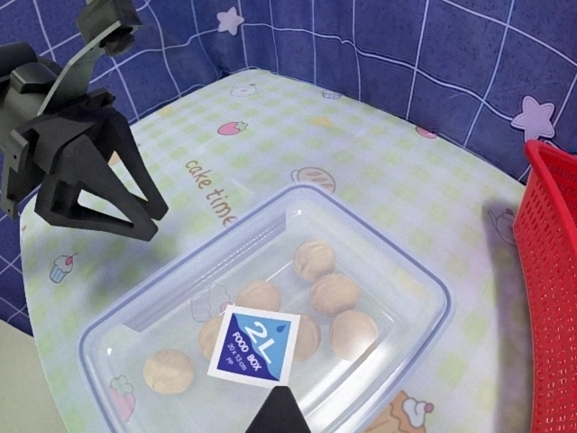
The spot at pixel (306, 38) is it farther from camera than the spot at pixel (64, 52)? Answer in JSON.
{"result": true}
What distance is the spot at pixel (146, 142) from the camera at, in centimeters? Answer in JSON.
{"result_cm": 39.6}
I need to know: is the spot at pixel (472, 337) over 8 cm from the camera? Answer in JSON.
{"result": true}
